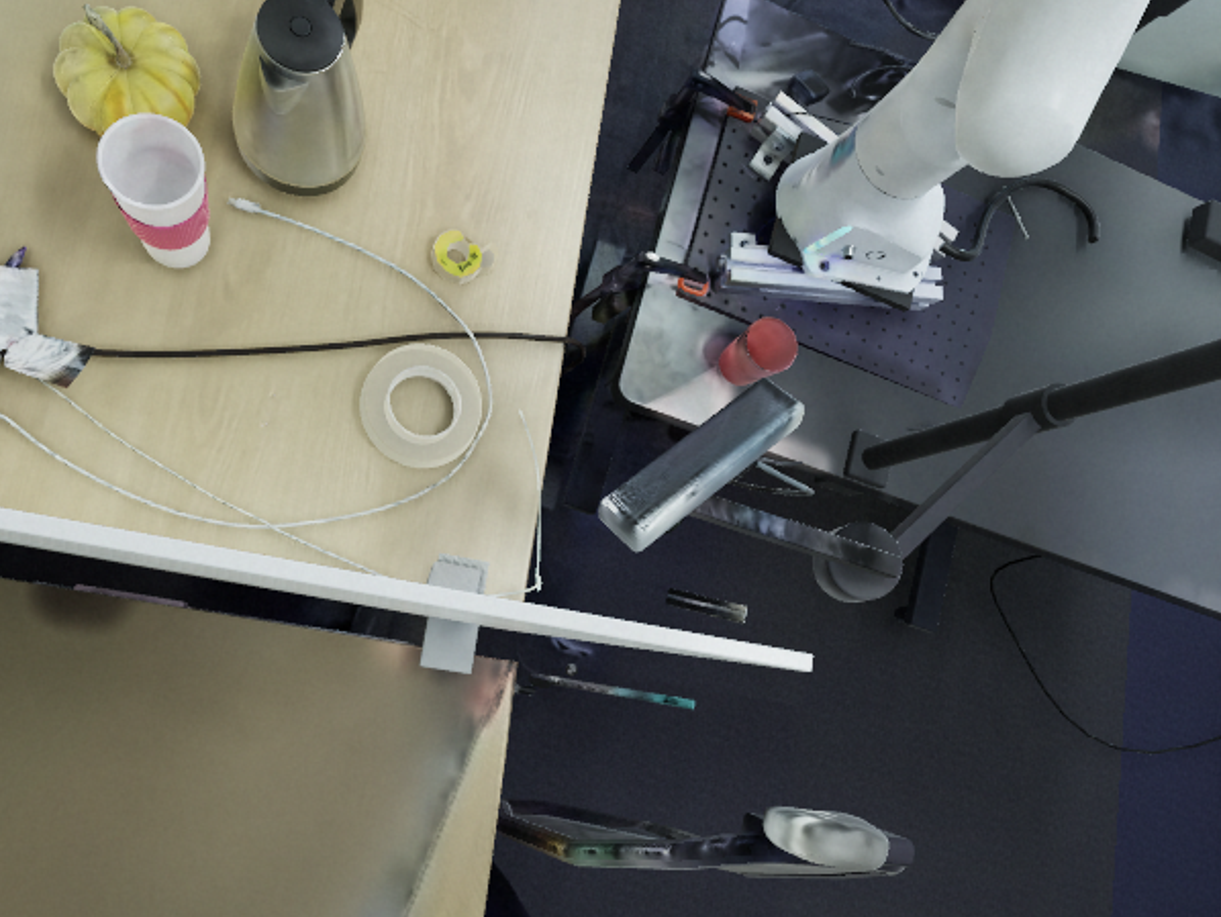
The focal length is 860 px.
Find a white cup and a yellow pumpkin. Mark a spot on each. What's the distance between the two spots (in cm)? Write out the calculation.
White cup: pixel (166, 182), depth ≈ 87.3 cm
Yellow pumpkin: pixel (141, 70), depth ≈ 88.1 cm
Gap in the image plane ≈ 12.1 cm
Depth gap = 88.1 - 87.3 = 0.8 cm
Straight-line distance = √(gap in the image plane² + depth gap²) = √(12.1² + 0.8²) = 12.1 cm
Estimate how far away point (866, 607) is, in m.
2.00
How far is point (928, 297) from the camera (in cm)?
111.9
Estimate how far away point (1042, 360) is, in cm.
121.5
